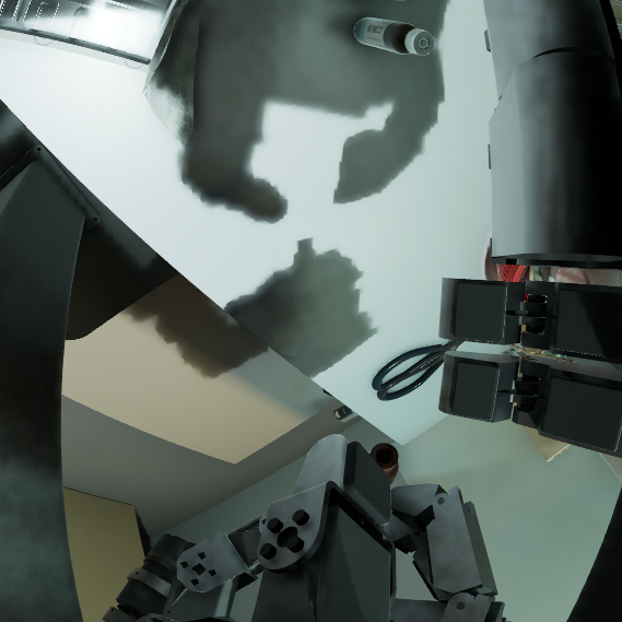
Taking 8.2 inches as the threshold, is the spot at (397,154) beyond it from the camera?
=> yes
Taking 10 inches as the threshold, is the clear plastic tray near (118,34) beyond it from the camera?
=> no
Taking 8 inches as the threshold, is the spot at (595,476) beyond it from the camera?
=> yes
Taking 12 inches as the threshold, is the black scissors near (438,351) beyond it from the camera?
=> yes
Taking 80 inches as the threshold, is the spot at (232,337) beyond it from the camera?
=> no
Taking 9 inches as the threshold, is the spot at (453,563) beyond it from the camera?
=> no
